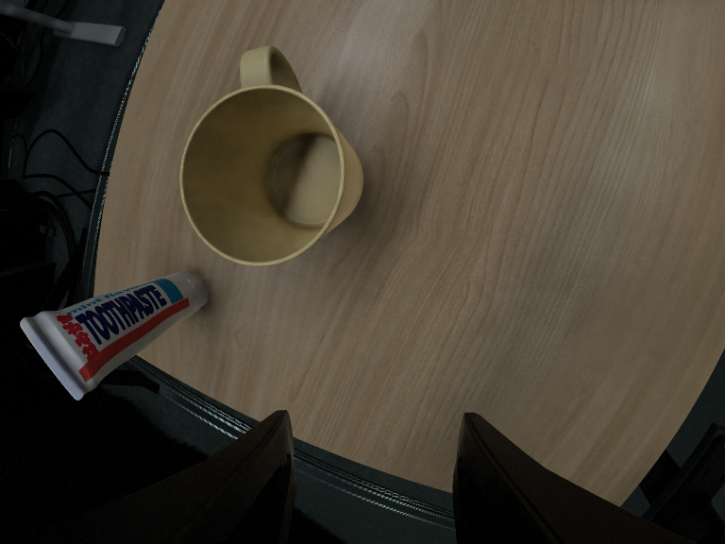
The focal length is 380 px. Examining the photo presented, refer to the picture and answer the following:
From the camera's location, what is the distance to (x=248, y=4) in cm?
24.1

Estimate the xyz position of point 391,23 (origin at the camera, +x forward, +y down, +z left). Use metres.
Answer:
(0.230, -0.179, -0.021)

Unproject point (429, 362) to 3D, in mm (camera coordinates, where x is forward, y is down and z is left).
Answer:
(277, 68, -51)

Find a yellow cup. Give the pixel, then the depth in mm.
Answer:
(265, 137), 227 mm

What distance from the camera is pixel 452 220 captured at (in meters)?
0.253

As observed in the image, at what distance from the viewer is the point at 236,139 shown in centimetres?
20.3

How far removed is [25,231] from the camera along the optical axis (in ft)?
2.986

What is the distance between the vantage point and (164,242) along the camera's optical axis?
0.294 metres

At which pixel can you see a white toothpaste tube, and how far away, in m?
(124, 330), 0.196 m

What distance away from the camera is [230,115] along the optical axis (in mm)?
178

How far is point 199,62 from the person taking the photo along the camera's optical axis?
25.7 centimetres

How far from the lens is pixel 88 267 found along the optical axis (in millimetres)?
1001

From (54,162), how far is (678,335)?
1656 millimetres

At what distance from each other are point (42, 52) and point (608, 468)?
1.992 meters

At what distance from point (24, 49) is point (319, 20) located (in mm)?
1764

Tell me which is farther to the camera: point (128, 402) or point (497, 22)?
point (128, 402)

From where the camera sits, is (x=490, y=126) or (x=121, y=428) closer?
(x=490, y=126)

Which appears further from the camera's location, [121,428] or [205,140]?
[121,428]

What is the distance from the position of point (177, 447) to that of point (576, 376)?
4.081 feet
